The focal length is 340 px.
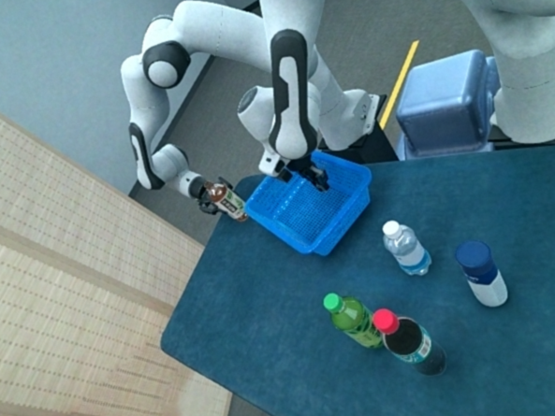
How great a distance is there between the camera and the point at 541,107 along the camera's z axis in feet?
2.35

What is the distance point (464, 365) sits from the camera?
616 mm

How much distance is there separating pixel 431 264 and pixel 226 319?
23.20 inches

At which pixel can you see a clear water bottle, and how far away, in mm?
(418,261), 711 mm

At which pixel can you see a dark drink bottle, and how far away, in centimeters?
(426, 360), 55.6 centimeters

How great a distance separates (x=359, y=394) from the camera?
26.90 inches

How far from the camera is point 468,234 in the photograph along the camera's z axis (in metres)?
0.75

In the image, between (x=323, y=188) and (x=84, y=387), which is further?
(x=84, y=387)

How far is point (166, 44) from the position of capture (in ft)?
2.68

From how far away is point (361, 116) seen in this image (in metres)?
1.09

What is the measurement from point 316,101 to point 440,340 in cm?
53.5

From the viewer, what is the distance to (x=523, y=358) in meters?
0.58

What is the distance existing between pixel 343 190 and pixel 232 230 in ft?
1.42

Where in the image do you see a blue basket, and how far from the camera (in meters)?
(357, 195), 0.841 meters

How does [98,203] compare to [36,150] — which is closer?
[36,150]

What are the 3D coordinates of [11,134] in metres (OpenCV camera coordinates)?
(-1.076, -0.295, 1.348)

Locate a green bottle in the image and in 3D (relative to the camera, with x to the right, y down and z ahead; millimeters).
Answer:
(350, 322), at (130, 208, 617)

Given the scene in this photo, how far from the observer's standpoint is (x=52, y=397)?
43.73 inches

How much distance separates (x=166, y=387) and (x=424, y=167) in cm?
137.7

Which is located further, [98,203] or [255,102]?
[98,203]

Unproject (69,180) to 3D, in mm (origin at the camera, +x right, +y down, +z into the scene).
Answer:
(-919, -116, 1473)

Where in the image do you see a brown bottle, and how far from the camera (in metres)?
(223,195), 1.079 metres
